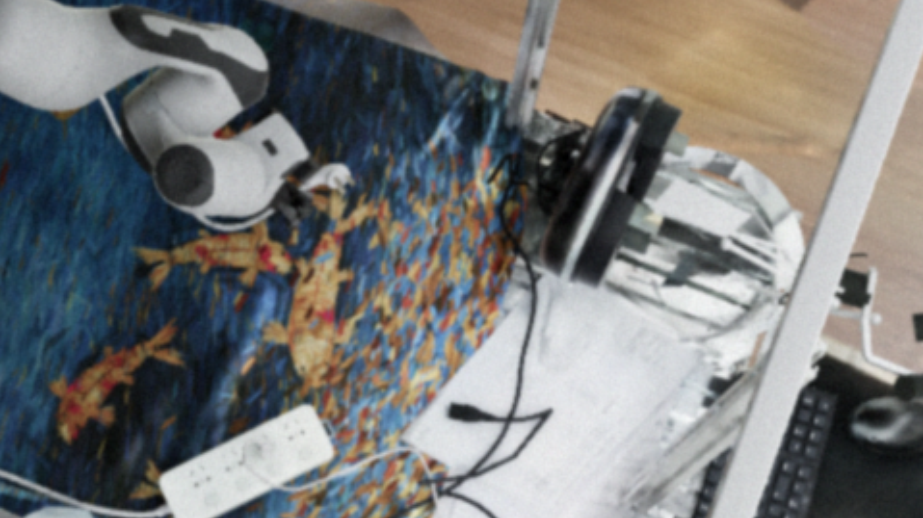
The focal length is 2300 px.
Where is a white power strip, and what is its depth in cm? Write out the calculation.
Position in the image: (313, 447)
Edges: (156, 512), (330, 425)
Apparent size = sqrt((330 - 156)**2 + (512 - 425)**2) = 195 px
True size ~ 23.5 cm
Distance from the camera = focal length * true size / apparent size = 2300 * 23.5 / 195 = 277.2 cm
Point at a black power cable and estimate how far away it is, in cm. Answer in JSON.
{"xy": [534, 295], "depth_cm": 281.8}
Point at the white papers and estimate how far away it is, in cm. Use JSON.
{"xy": [594, 353], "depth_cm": 281.0}
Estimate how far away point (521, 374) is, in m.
2.803
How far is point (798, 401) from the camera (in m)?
2.786
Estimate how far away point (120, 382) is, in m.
2.823
